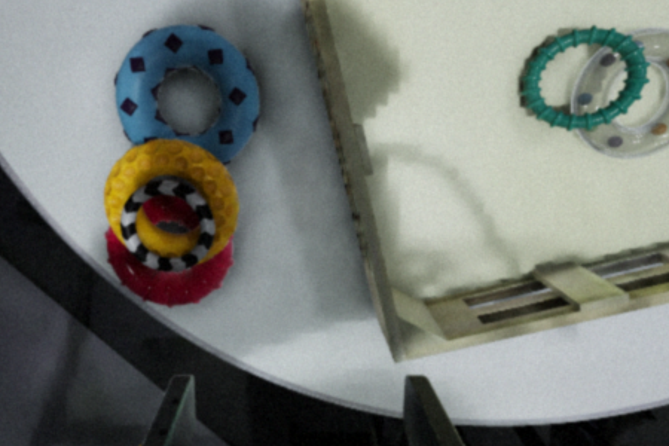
vertical offset of the blue ring at pixel (180, 40) from the tool axis in the gripper frame?
[a] down by 0.142 m [b] up by 0.142 m
Answer: b
By how much, and which way, is the blue ring at pixel (180, 40) off to the side of the gripper?
[a] right by 0.069 m [b] left by 0.069 m
Answer: b
How far does the hand need to go straight ahead to be even with the green ring at pixel (638, 78)?
[a] 0.107 m [b] 0.032 m [c] 0.058 m
Answer: a
In this wrist-cam shot, is the yellow ring at pixel (155, 156) on the left or the right side of the fingers?
[a] right [b] left
Answer: b
How distant is the point at (286, 0) from the gripper fingertips?
[a] 0.494 m [b] 0.336 m [c] 0.229 m [d] 0.726 m
Answer: c
Report the horizontal and vertical correction that brings the gripper in line with the green ring at pixel (638, 78).
[a] right by 0.203 m, then down by 0.118 m [b] right by 0.203 m, then up by 0.118 m [c] left by 0.203 m, then up by 0.118 m [d] left by 0.203 m, then down by 0.118 m
Answer: b
